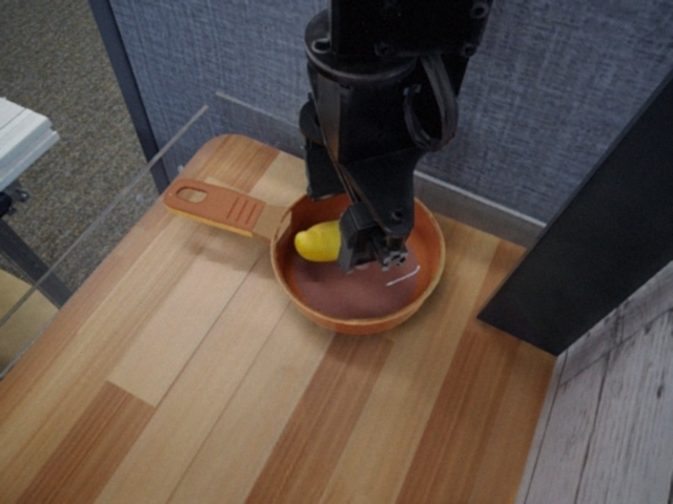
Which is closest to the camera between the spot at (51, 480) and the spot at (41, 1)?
The spot at (51, 480).

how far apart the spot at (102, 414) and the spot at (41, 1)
~55.9 inches.

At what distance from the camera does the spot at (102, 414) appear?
~9.4 inches.

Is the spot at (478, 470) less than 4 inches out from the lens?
Nope.

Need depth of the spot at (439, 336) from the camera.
~10.4 inches.

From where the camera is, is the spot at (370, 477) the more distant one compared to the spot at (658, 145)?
Yep.

